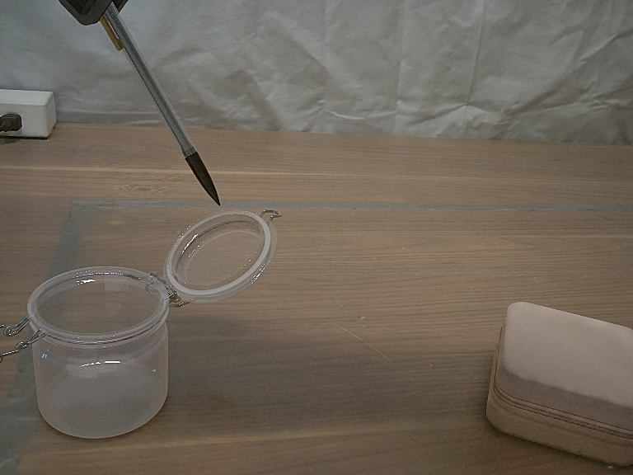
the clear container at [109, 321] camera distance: 44.1 centimetres.
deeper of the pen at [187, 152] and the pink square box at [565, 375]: The pink square box.
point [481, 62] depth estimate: 98.6 centimetres.
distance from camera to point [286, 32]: 89.9 centimetres.
